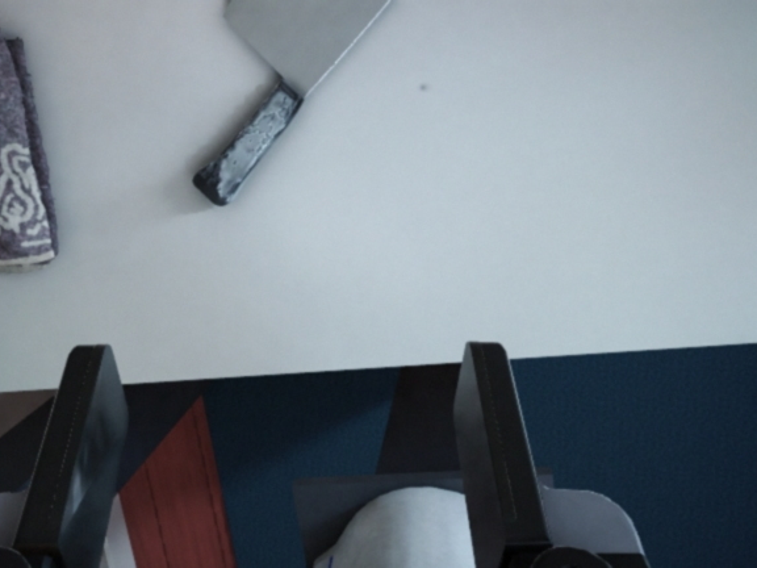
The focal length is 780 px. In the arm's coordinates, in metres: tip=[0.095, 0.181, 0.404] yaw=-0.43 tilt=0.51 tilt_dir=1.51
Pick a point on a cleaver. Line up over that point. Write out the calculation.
Cleaver: pixel (306, 30)
Where the gripper would land: (428, 140)
Gap right in the image ~ -0.085 m
Gap up in the image ~ 0.073 m
Image right, in the arm's axes = (cos(yaw), sin(yaw)) = (cos(-0.43), sin(-0.43)) = (0.909, -0.417)
Image up, in the arm's axes = (-sin(yaw), cos(yaw)) = (0.417, 0.909)
Move = gap right * image right + gap up * image up = -0.085 * (0.909, -0.417) + 0.073 * (0.417, 0.909) = (-0.047, 0.102) m
New position = tip + move = (0.095, 0.181) + (-0.047, 0.102) = (0.048, 0.283) m
Length of the move = sqrt((-0.047)**2 + 0.102**2) = 0.112 m
Already lined up (within 0.02 m)? 0.112 >= 0.02, so no
